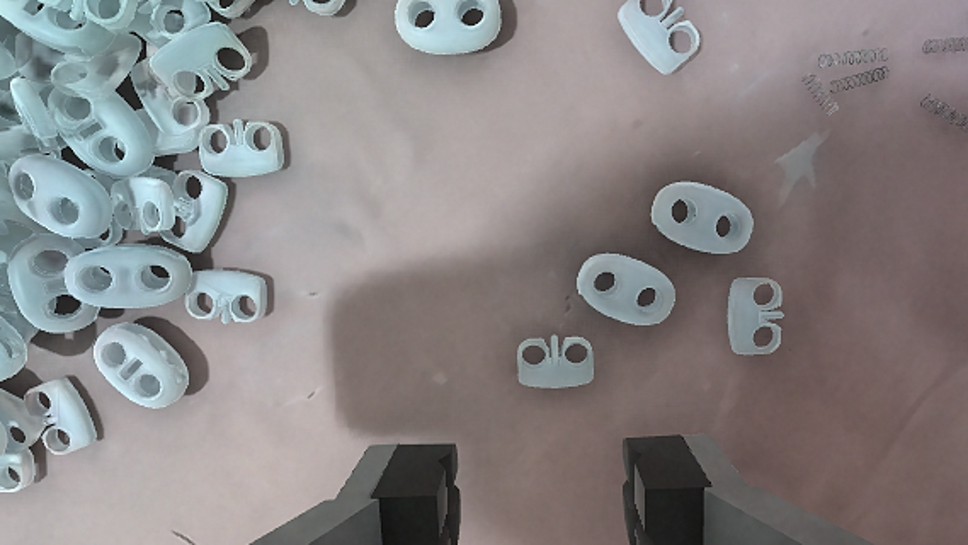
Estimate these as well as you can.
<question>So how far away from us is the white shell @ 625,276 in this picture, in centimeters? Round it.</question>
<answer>10cm</answer>
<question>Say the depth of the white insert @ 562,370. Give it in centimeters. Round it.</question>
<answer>11cm</answer>
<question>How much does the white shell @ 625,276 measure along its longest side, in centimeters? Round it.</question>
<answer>2cm</answer>
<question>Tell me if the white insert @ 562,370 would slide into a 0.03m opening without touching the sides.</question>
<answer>Yes</answer>
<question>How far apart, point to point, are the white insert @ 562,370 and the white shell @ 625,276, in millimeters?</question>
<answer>27mm</answer>
